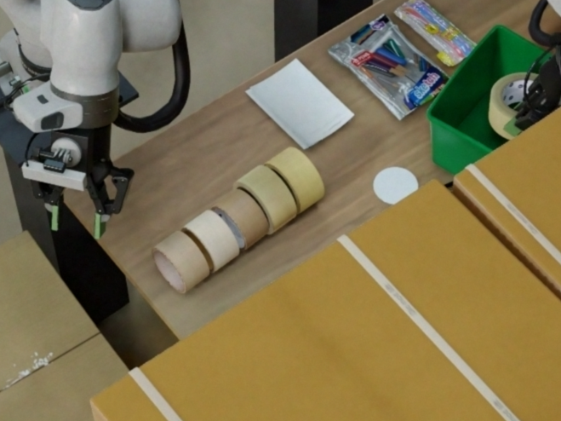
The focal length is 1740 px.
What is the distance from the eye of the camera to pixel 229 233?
106.85 inches

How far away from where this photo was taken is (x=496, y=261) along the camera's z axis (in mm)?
2051

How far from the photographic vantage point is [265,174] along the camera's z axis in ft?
9.02

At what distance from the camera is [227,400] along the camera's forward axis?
1.95m

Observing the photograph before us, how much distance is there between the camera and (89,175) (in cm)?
228.3

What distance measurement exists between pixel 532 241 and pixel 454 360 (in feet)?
0.62

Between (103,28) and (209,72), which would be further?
(209,72)

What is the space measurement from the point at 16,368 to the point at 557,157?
120.2cm

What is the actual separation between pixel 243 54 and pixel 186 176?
109.0cm

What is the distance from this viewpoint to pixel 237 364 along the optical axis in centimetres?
197.8

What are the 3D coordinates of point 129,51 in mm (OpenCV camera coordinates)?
(-197, -208, 2286)

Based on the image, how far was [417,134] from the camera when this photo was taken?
2.91 m

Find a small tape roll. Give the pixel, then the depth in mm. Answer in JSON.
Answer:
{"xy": [187, 265], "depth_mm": 2686}

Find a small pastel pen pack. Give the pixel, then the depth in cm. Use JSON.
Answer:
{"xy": [454, 48], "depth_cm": 299.4}

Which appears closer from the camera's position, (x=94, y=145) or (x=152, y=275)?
(x=94, y=145)

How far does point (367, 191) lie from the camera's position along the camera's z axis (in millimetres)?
2849

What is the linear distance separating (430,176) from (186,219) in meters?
0.41

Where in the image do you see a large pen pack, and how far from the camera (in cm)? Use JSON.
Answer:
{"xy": [372, 48], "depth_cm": 298.3}

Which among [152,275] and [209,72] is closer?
[152,275]

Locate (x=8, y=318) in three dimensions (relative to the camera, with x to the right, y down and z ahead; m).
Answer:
(-0.471, 0.186, 3.023)
